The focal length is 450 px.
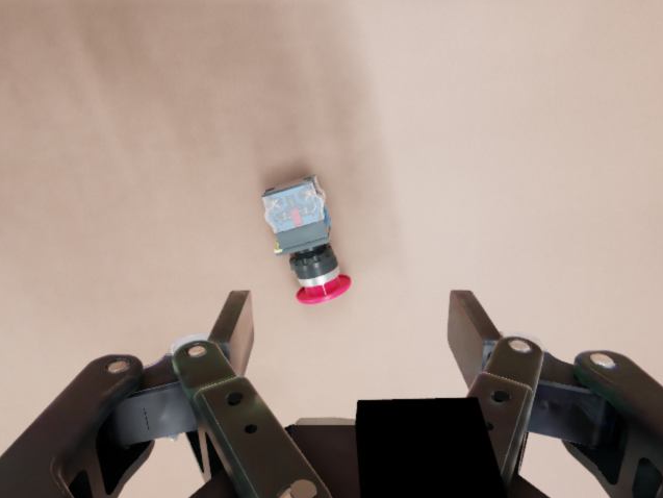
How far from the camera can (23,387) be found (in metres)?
0.362

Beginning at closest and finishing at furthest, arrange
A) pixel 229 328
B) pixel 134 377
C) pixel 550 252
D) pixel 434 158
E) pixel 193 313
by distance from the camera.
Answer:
1. pixel 134 377
2. pixel 229 328
3. pixel 434 158
4. pixel 550 252
5. pixel 193 313

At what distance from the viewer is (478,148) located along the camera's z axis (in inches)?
11.35

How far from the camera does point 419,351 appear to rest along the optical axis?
0.345 meters

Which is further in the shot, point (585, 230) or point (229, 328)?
point (585, 230)

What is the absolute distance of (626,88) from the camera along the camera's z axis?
27.4cm

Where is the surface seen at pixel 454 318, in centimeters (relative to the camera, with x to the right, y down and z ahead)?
(4.3, 2.4, 15.6)

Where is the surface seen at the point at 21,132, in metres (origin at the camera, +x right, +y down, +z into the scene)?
(-0.199, -0.074, 0.288)

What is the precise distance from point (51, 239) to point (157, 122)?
11.7 centimetres

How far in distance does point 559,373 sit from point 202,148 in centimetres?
24.5

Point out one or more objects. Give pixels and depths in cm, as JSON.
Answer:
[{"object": "red button", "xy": [307, 220], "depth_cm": 27.5}]

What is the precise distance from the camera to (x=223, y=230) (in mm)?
311

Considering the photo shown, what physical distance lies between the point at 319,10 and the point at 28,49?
6.93 inches

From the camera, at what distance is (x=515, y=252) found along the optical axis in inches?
12.37

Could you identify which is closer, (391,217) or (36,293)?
(391,217)

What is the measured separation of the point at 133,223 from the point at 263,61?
14.0cm

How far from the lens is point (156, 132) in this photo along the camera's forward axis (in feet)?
0.942

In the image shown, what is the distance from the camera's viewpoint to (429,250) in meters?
0.314
